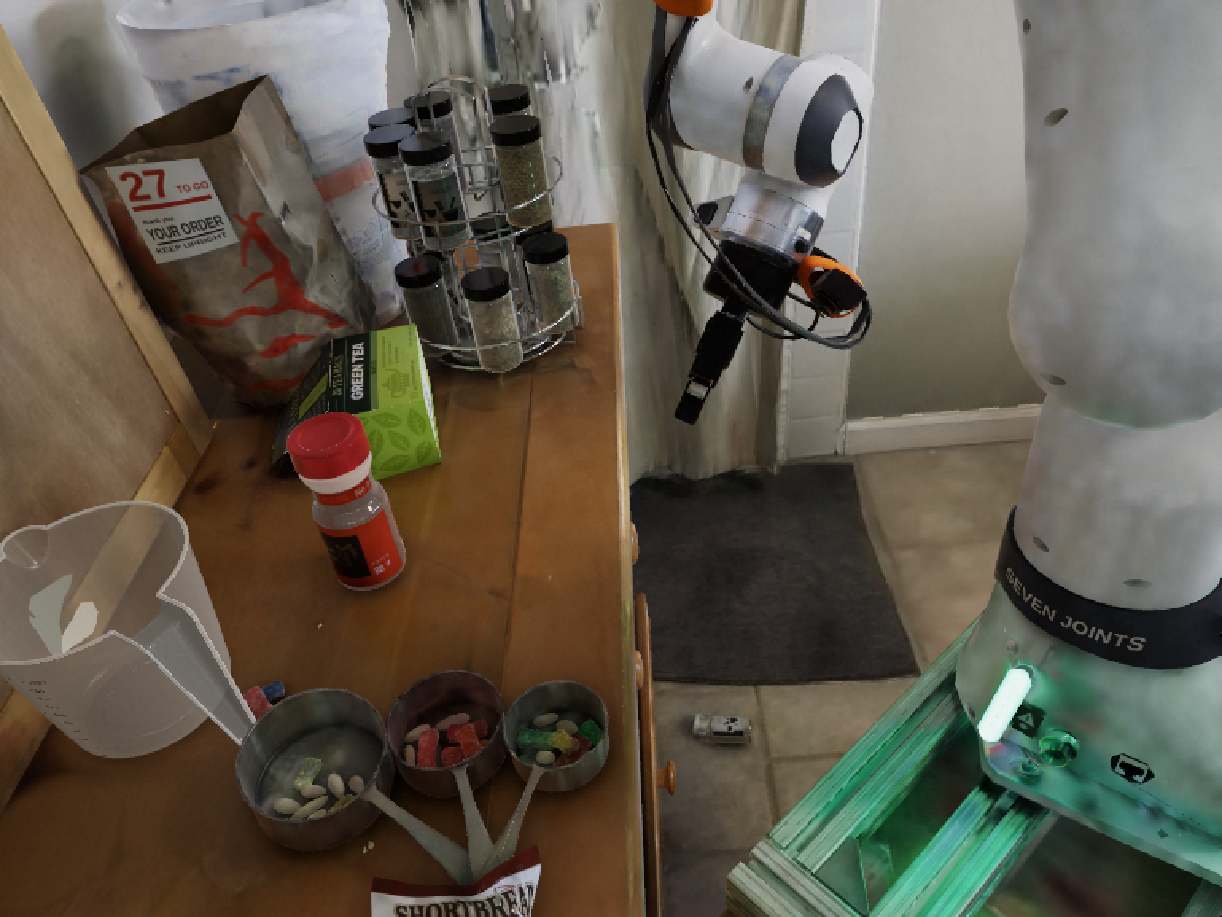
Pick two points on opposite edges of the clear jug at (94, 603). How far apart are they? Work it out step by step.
Real span: about 16.3 cm
Endpoints: (64, 517), (148, 753)
Span in pixels = sqrt((148 - 64)^2 + (753 - 517)^2) = 251 px
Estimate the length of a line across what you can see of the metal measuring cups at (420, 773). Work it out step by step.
Real span: about 19.7 cm
Endpoints: (237, 756), (574, 788)
Span in pixels = sqrt((574 - 237)^2 + (788 - 756)^2) = 339 px
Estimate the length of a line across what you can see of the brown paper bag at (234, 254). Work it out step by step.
Real span: about 17.4 cm
Endpoints: (145, 297), (327, 210)
Span in pixels = sqrt((327 - 145)^2 + (297 - 210)^2) = 202 px
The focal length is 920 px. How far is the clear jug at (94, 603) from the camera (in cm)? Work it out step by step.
Depth = focal length * real span / span in pixels = 920 * 16.3 / 251 = 59.7 cm
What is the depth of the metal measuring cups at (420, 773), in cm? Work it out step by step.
Depth = focal length * real span / span in pixels = 920 * 19.7 / 339 = 53.5 cm
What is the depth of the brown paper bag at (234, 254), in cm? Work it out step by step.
Depth = focal length * real span / span in pixels = 920 * 17.4 / 202 = 79.2 cm
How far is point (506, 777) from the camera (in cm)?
55.5
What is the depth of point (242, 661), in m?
0.649
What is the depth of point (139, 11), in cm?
87.6
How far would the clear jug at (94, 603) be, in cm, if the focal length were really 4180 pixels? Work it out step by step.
Depth = focal length * real span / span in pixels = 4180 * 16.3 / 251 = 271.5 cm
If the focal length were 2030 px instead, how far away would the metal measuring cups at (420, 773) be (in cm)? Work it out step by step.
Depth = focal length * real span / span in pixels = 2030 * 19.7 / 339 = 118.0 cm
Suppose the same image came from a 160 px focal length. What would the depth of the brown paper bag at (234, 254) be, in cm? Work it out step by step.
Depth = focal length * real span / span in pixels = 160 * 17.4 / 202 = 13.8 cm
